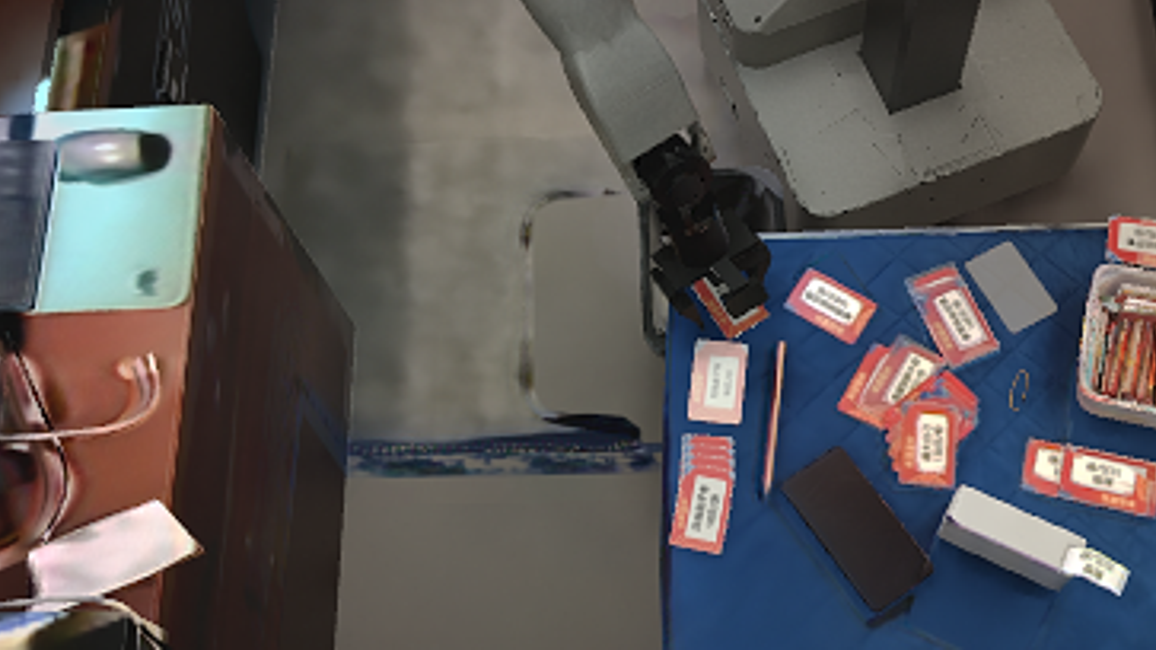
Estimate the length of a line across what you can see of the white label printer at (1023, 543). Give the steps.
Real span: about 17.7 cm
Edge pixels: (949, 509), (1123, 589)
Apparent span = sqrt((1123 - 949)^2 + (589 - 509)^2) = 192 px
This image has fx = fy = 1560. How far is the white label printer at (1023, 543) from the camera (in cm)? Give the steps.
Depth = focal length * real span / apparent span = 1560 * 17.7 / 192 = 143.8 cm
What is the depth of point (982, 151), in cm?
235.2
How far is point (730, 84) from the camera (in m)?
2.535
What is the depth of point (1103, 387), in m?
1.618
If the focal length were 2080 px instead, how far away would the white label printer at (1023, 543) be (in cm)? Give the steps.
Depth = focal length * real span / apparent span = 2080 * 17.7 / 192 = 191.8 cm
